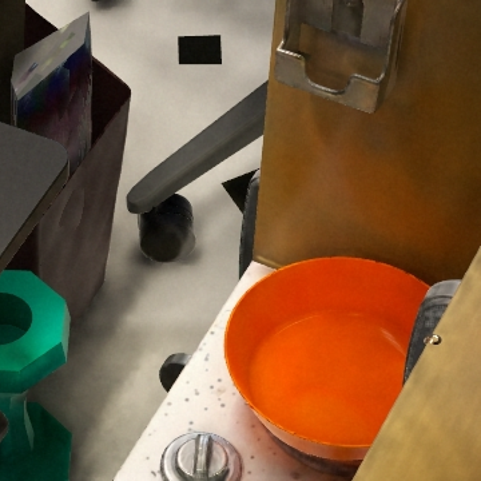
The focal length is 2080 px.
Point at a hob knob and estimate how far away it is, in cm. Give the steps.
Pixel: (195, 452)
Edge pixels: (175, 457), (228, 457)
Size in pixels = 228 - 175 = 53 px
True size: about 3.4 cm
Distance from the camera = focal length * true size / size in pixels = 2080 * 3.4 / 53 = 133.4 cm
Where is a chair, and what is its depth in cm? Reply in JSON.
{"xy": [167, 210], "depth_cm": 219.9}
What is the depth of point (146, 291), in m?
2.203
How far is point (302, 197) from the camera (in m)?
1.411
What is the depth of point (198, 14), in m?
2.495
